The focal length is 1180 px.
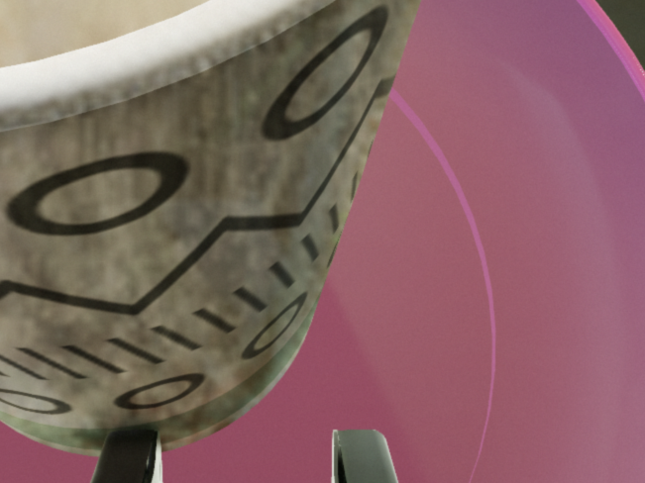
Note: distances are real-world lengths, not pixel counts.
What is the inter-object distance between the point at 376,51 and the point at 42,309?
3.6 cm

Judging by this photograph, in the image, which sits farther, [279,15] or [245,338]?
[245,338]

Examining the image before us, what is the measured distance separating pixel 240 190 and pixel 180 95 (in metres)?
0.020

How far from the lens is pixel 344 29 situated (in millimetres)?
81

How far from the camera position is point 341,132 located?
0.328 feet

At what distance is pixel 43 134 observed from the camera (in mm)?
70

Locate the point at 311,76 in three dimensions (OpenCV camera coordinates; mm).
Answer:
(-1, -12, 83)

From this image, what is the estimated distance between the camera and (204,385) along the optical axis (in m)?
0.142

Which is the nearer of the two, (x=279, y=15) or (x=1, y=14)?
(x=279, y=15)

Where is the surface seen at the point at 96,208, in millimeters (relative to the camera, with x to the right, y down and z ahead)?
(-16, -2, 83)

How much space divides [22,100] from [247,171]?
30 millimetres

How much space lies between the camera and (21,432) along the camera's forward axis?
0.166 meters

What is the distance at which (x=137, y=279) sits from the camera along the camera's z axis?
3.90 inches

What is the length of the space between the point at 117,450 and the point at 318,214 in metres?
0.048

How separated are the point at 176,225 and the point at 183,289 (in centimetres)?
1.6

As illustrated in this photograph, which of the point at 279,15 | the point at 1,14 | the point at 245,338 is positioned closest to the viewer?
the point at 279,15

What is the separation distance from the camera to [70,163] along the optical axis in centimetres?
7.5

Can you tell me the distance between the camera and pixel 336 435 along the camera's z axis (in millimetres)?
152

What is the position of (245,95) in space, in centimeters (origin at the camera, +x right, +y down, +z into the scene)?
(-0.5, -1.0, 7.8)

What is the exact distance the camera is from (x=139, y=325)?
0.363 feet

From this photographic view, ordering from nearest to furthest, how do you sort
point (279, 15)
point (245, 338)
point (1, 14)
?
1. point (279, 15)
2. point (245, 338)
3. point (1, 14)

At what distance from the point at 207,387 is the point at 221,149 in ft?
0.215
